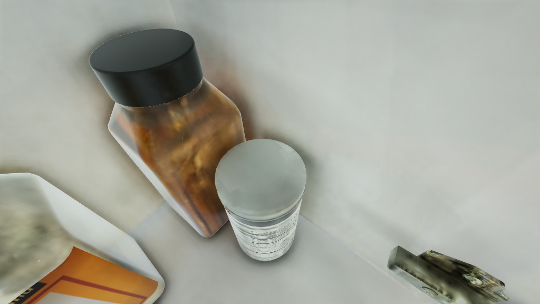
Question: Determine the distance from the surface at (161,254) to the surface at (238,65). In millimeters, please. Leave out the unit.
Answer: 189

Question: Quick check: how far is the surface at (73,177) from the surface at (394,4)? In millimeters, please. Leave out the unit.
Answer: 214

Question: how far past the surface at (379,141) is the surface at (161,254), depth-wise
In millimeters, please. Leave out the unit.
Answer: 95

Question: Give an estimate of the distance between the surface at (13,167) and the surface at (335,102). In millimeters, please. Leave out the unit.
Answer: 190

